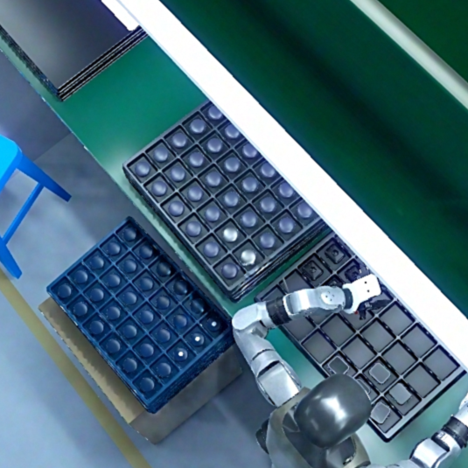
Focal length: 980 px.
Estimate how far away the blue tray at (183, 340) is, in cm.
273.8
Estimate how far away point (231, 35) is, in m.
2.677
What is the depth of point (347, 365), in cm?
231.6
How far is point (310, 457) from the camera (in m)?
1.930
